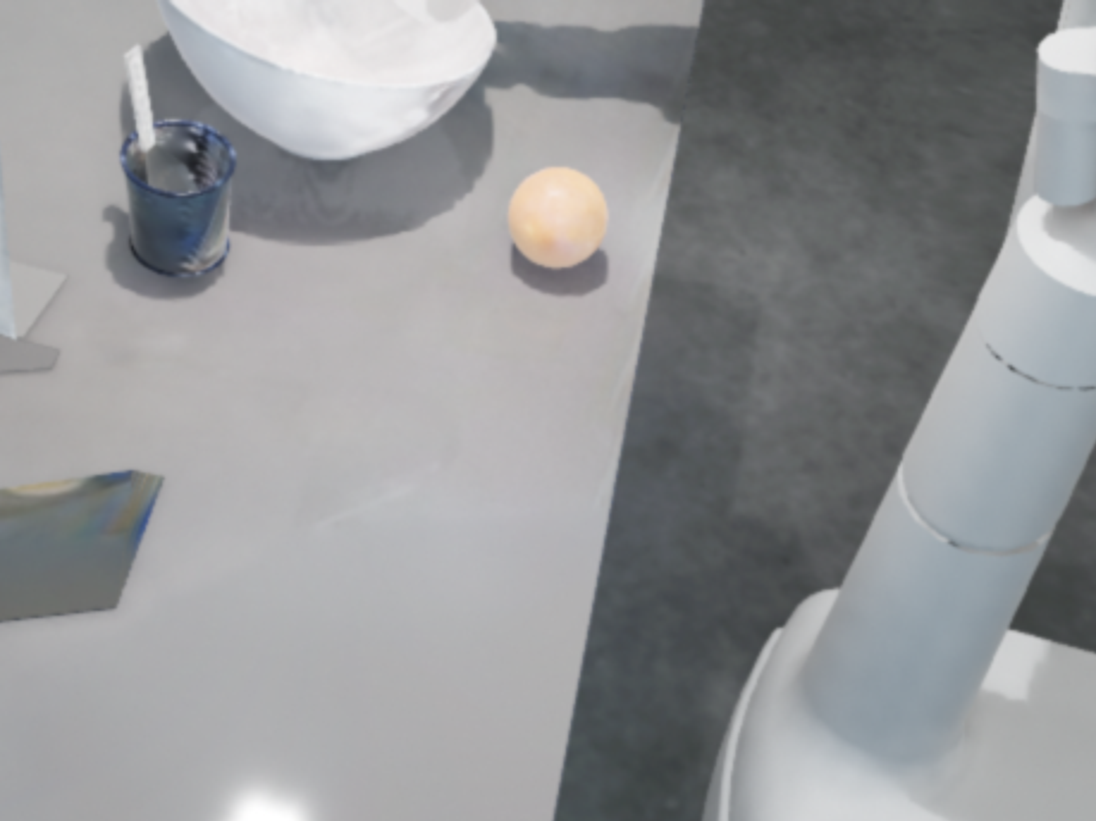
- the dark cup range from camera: 1.73 m
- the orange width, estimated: 0.09 m
